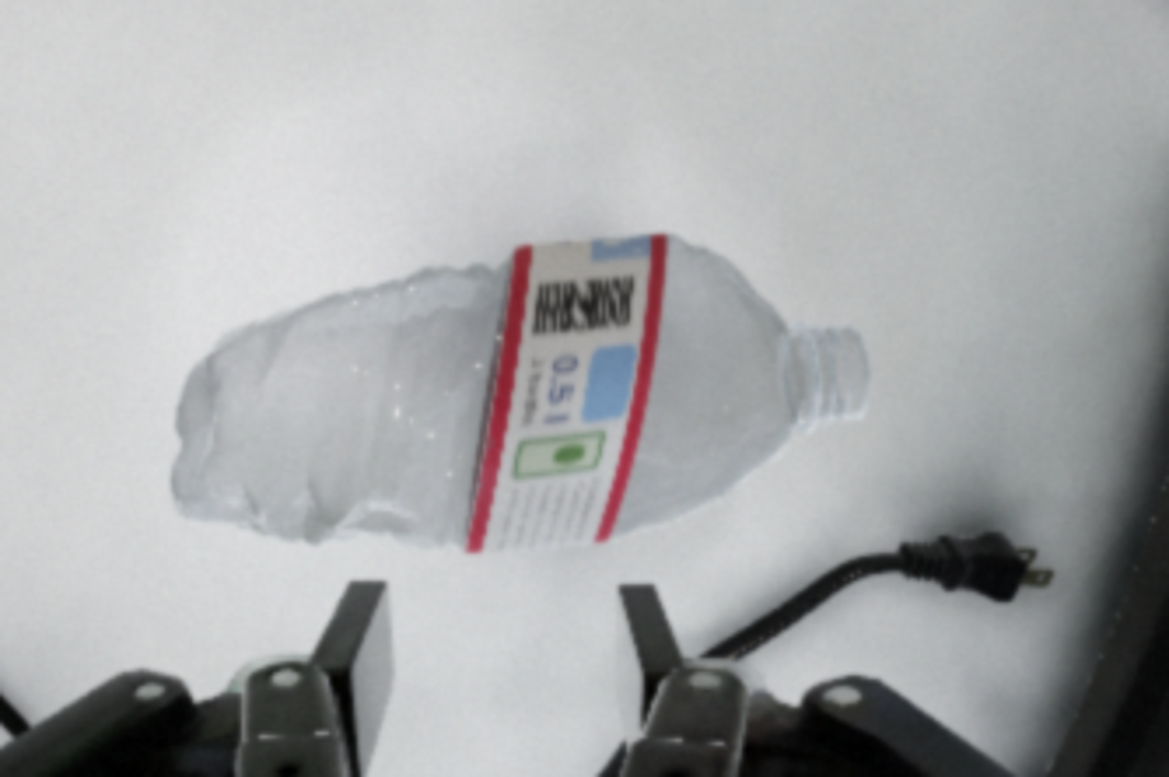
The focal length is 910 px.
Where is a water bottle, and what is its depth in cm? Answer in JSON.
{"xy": [407, 407], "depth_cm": 21.2}
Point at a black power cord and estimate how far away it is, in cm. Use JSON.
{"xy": [946, 558], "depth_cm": 25.7}
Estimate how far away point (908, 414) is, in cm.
26.8
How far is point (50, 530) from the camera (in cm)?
26.7
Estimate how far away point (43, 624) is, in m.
0.274
